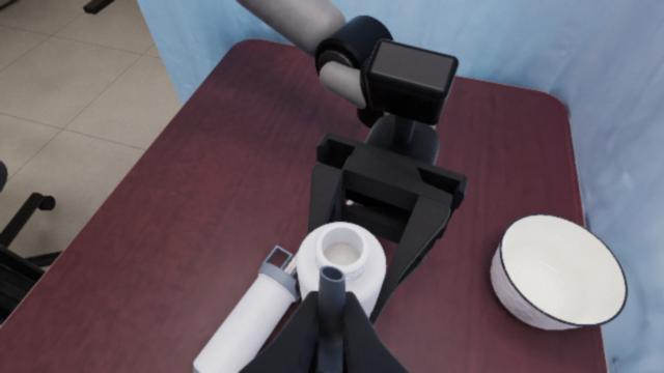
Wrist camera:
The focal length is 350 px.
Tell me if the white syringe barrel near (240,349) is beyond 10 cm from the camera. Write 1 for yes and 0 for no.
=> 1
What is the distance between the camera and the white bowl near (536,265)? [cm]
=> 40.6 cm
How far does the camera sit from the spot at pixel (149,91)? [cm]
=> 171.6 cm
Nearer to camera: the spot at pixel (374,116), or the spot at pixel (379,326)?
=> the spot at pixel (374,116)
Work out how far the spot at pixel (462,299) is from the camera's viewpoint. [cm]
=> 38.6 cm
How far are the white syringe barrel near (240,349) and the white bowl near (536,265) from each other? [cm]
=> 33.9 cm
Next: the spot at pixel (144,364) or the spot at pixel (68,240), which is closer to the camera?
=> the spot at pixel (144,364)
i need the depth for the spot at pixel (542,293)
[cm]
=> 38.6 cm
